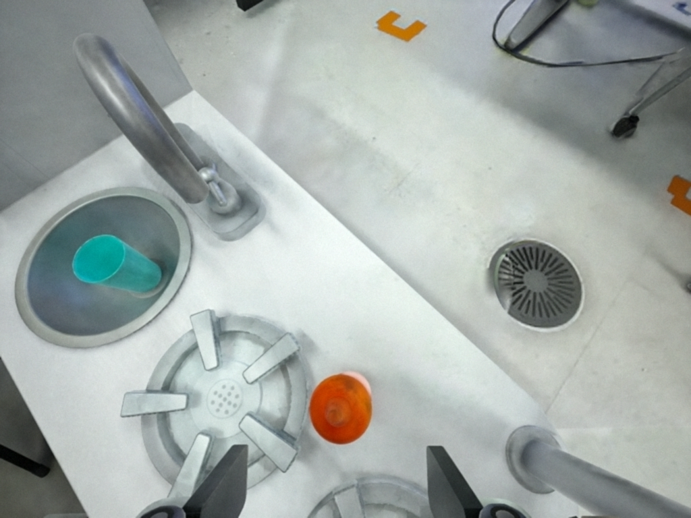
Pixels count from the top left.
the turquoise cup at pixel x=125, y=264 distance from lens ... 27.8 cm
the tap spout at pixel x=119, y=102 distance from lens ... 14.5 cm
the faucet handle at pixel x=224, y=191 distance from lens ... 25.6 cm
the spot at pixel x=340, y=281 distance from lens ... 27.3 cm
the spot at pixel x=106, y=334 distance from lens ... 25.5 cm
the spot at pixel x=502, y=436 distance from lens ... 23.0 cm
